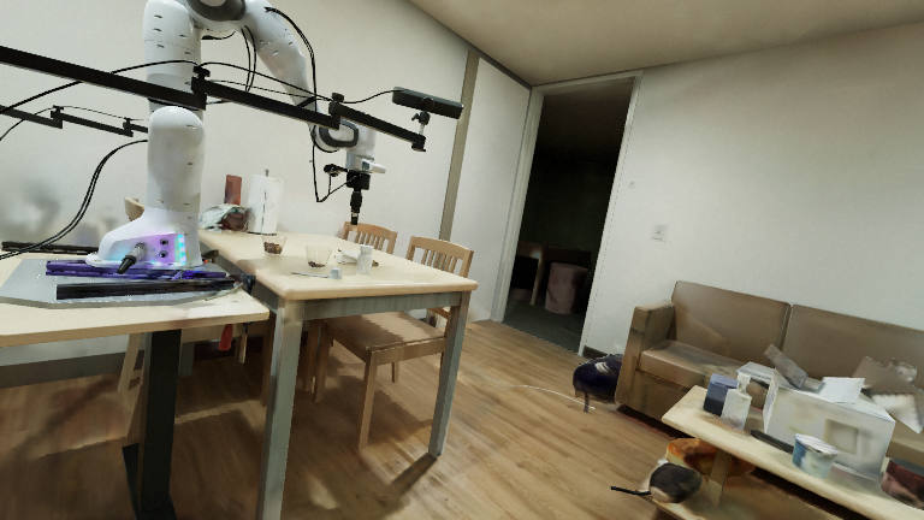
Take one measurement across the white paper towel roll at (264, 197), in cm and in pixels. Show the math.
True size: about 28.0 cm
Edges: (259, 233), (268, 177)
Size in pixels = sqrt((268 - 259)^2 + (233 - 177)^2) = 57 px
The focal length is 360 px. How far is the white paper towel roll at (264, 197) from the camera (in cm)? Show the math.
Depth = focal length * true size / size in pixels = 360 * 28.0 / 57 = 176.8 cm
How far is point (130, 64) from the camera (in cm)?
159.8
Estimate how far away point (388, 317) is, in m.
1.899
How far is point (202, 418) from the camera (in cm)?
153.6
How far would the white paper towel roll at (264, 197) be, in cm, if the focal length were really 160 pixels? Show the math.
Depth = focal length * true size / size in pixels = 160 * 28.0 / 57 = 78.6 cm
